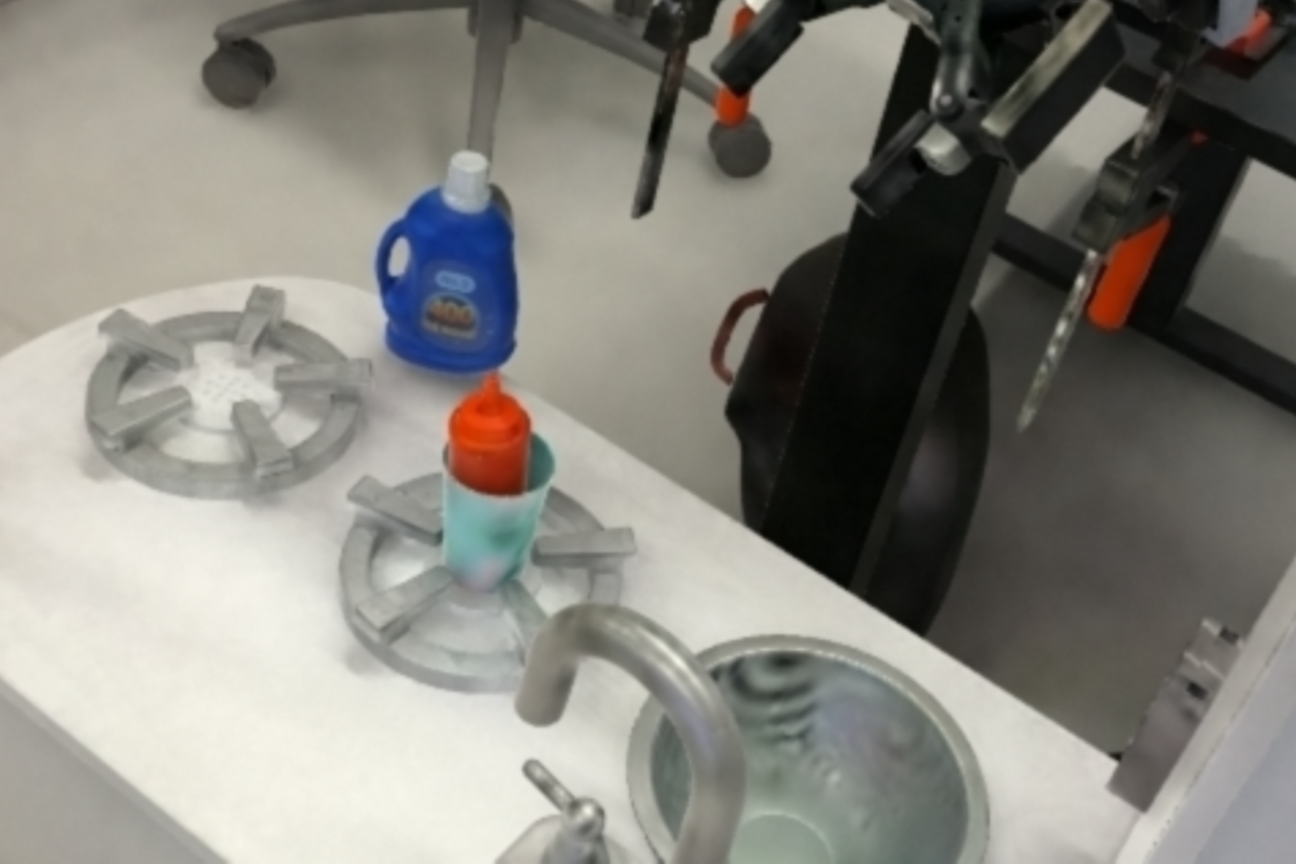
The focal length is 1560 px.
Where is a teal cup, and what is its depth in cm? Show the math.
Position in the image: (482, 534)
Edges: (442, 512), (540, 512)
Size in pixels = 540 − 442 = 98 px
Real size ≈ 4.3 cm
Depth = focal length × real size / size in pixels = 1560 × 4.3 / 98 = 68.4 cm
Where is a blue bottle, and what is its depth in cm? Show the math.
Position in the image: (474, 326)
Edges: (377, 280), (516, 280)
Size in pixels = 516 − 377 = 139 px
Real size ≈ 7.6 cm
Depth = focal length × real size / size in pixels = 1560 × 7.6 / 139 = 85.3 cm
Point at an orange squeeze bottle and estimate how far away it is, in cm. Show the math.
Position in the image: (485, 455)
Edges: (448, 436), (529, 436)
Size in pixels = 529 − 448 = 81 px
Real size ≈ 3.5 cm
Depth = focal length × real size / size in pixels = 1560 × 3.5 / 81 = 67.4 cm
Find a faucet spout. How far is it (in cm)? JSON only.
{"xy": [701, 736], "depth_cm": 51.6}
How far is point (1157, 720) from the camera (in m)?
0.611
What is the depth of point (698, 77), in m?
1.858
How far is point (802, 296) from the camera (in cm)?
123.3
